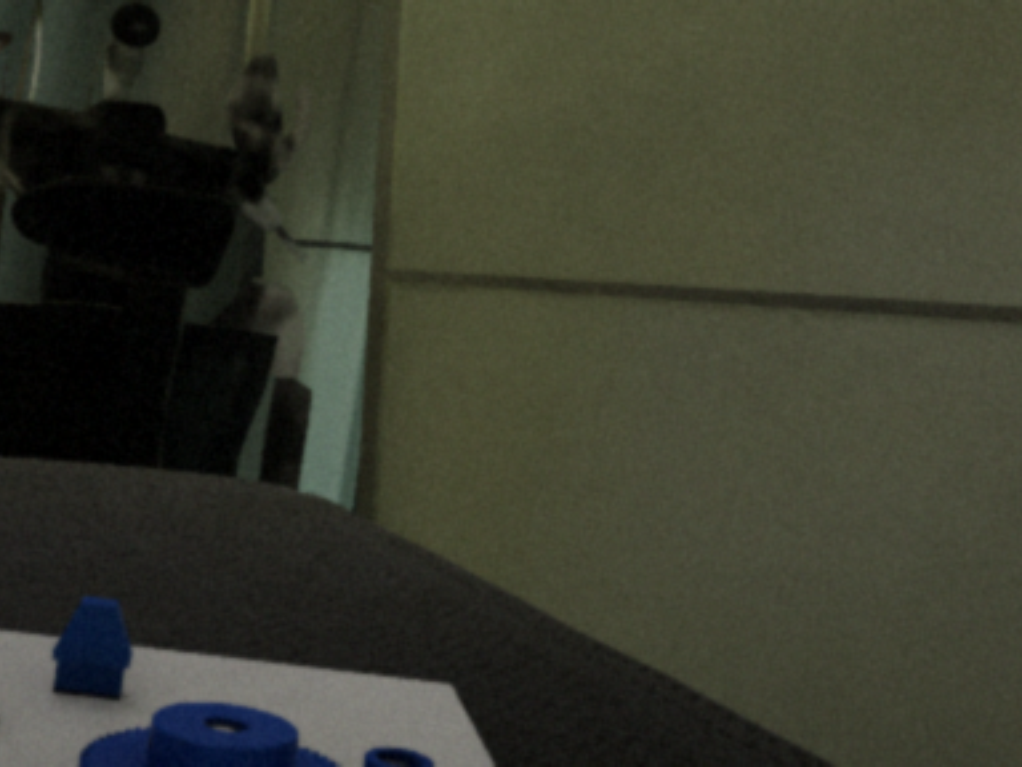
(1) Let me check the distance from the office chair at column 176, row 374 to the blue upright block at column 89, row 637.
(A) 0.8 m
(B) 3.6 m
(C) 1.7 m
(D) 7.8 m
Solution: C
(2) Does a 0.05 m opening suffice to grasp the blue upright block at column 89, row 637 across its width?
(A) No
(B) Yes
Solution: B
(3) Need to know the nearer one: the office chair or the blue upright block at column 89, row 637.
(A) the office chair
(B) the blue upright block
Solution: B
